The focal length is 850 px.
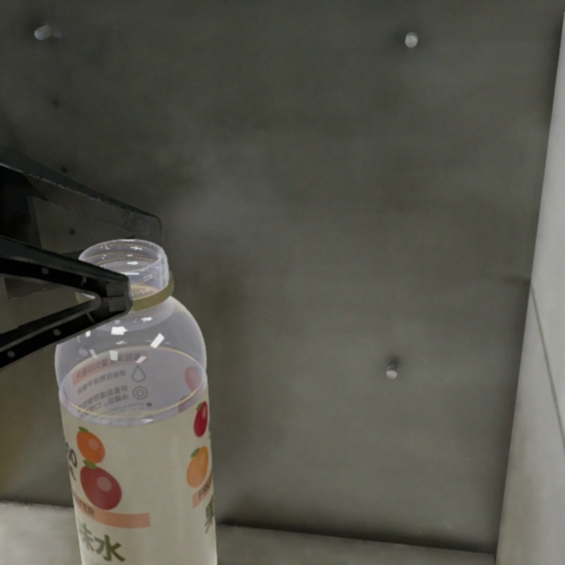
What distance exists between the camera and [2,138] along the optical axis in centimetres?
39.3

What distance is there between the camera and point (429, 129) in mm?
358

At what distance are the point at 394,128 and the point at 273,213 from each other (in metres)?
0.067

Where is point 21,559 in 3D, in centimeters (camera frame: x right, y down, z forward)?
(-13.8, 14.7, 45.3)

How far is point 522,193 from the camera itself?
363 millimetres

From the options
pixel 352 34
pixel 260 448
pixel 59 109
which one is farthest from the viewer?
pixel 260 448

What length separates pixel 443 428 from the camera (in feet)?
1.386

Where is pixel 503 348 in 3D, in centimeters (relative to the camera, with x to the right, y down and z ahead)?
(10.3, 3.1, 39.7)

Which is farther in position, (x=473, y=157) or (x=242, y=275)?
(x=242, y=275)

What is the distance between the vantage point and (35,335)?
0.317 meters

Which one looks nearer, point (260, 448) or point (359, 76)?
point (359, 76)

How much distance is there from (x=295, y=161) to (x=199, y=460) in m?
0.135

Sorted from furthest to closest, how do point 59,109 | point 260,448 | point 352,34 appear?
point 260,448, point 59,109, point 352,34

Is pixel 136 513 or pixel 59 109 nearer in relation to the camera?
pixel 136 513

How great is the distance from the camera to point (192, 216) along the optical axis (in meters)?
0.394

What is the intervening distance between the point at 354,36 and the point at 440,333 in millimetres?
142

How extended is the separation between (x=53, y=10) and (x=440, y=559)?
0.329m

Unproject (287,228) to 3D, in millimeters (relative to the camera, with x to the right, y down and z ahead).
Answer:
(2, -25, 389)

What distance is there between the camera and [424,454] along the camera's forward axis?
1.414ft

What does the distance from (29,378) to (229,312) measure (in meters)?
0.121

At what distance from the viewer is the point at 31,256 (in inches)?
12.01

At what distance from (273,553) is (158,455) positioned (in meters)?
0.144

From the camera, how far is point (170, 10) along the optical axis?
35.4 centimetres
